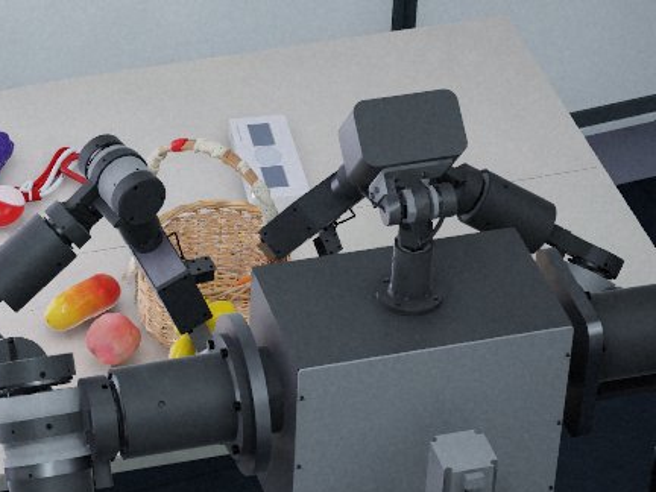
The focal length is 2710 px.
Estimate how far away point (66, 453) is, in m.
2.681
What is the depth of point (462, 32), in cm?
395.0
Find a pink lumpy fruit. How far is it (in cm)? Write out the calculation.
Location: (114, 339)
Edge pixels: (94, 320), (130, 356)
Size in the image = sqrt((130 - 94)**2 + (356 - 320)**2) = 51 px
Physical size ~ 6.2 cm
Distance = focal length * physical size / size in the image = 2710 * 6.2 / 51 = 329.5 cm
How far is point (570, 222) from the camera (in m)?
3.585
